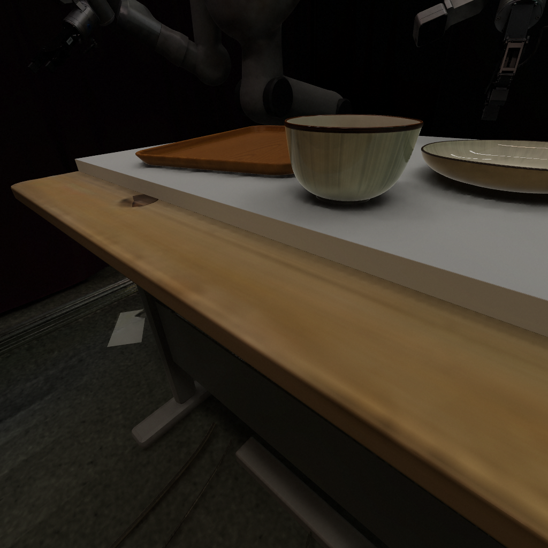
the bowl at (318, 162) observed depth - 0.243 meters
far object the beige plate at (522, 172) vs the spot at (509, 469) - the beige plate at (522, 172)
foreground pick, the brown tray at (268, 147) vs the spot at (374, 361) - the spot at (374, 361)
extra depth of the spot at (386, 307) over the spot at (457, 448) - 0.071 meters
